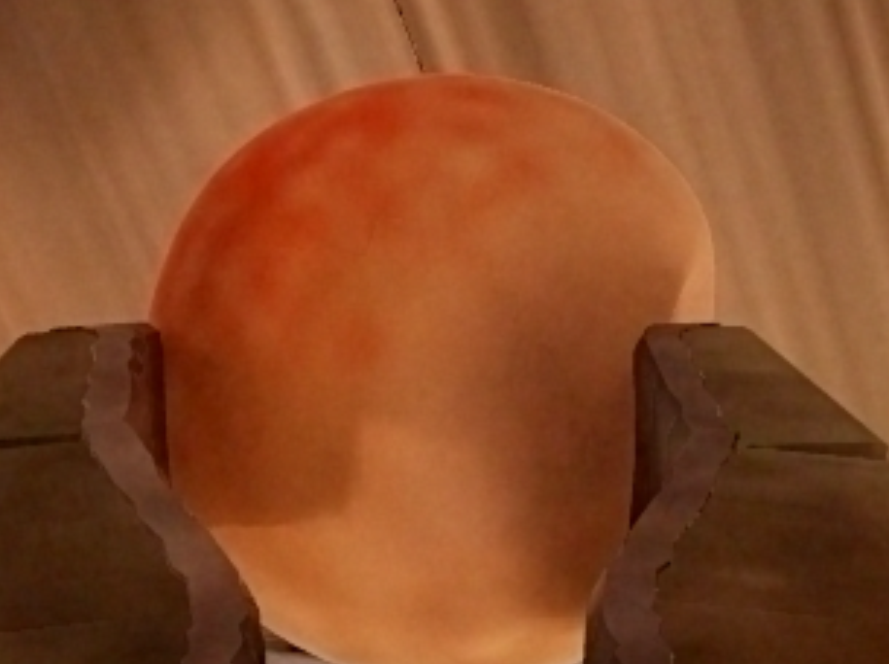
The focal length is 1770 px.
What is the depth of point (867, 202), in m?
0.350
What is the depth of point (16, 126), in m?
0.338
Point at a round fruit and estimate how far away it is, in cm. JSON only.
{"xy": [386, 304], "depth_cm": 16.6}
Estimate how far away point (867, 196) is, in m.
0.350
